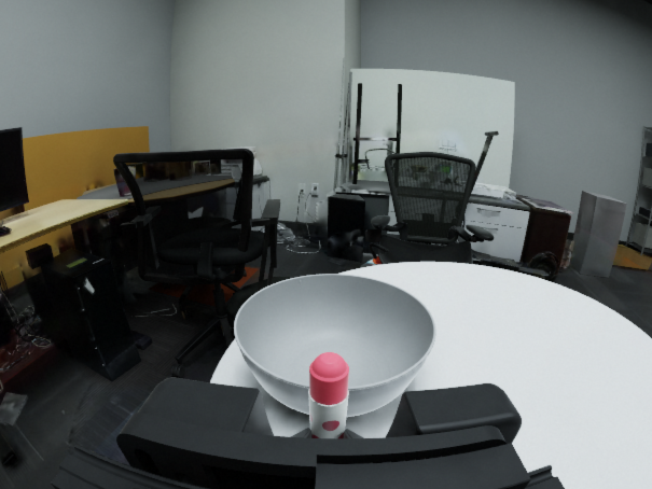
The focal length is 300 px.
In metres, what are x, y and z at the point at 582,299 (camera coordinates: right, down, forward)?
(0.437, 0.093, 0.384)

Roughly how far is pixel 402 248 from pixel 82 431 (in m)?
1.669

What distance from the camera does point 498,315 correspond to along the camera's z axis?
36.6cm

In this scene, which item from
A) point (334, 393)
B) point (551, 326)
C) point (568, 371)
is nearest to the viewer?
point (334, 393)

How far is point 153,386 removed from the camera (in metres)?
1.067

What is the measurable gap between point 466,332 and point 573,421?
174mm

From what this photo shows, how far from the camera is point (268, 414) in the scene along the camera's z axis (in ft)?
0.740

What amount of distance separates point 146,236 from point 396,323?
1.188m

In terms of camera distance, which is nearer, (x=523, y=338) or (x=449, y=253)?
(x=523, y=338)

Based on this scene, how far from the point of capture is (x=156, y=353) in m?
1.271

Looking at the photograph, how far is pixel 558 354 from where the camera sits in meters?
0.272

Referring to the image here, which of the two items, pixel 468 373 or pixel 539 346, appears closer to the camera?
pixel 468 373

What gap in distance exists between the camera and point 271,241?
3.984 ft

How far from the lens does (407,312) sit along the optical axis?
29.0 centimetres

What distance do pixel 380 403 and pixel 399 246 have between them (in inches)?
53.14

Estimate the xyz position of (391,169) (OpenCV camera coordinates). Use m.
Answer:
(0.371, -0.423, 1.659)

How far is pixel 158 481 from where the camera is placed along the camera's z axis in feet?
0.101

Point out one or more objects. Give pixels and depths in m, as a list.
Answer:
- gray bowl [377,324]: 0.317 m
- computer tower [73,291]: 0.884 m
- polka dot tube [334,421]: 0.121 m
- desk chair [204,185]: 1.092 m
- mesh office chair [424,189]: 1.627 m
